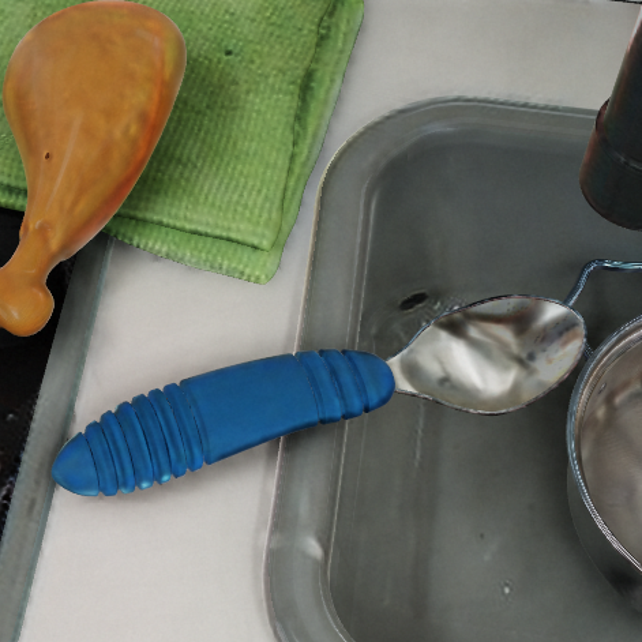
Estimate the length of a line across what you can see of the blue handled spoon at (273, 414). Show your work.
Physical size ≈ 13.4 cm
Opposite edges: (52, 472), (587, 332)
Apparent size = √((587 - 52)² + (472 - 332)²) = 553 px
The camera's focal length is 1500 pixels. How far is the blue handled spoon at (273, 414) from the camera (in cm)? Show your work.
Depth = focal length × physical size / apparent size = 1500 × 13.4 / 553 = 36.3 cm
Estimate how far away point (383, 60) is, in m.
0.417
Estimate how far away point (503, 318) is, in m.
0.371
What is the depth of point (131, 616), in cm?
32.9
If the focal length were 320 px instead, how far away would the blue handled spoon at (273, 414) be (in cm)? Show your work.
Depth = focal length × physical size / apparent size = 320 × 13.4 / 553 = 7.8 cm
